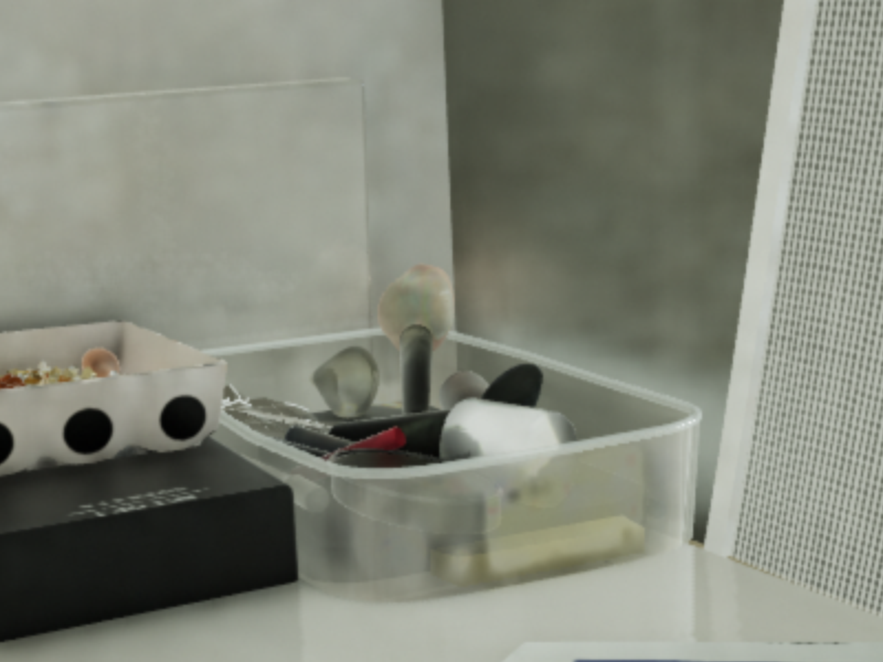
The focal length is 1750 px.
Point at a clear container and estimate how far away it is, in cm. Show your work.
Location: (608, 504)
Endpoints: (294, 492), (701, 418)
Size in the image = sqrt((701 - 294)^2 + (492 - 418)^2) = 414 px
Actual size ≈ 14.6 cm
Depth = focal length * actual size / size in the image = 1750 * 14.6 / 414 = 61.7 cm
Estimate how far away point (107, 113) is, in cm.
70.6
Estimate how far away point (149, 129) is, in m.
0.716
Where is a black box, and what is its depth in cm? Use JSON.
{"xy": [188, 508], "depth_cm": 57.3}
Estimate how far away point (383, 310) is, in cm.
76.9
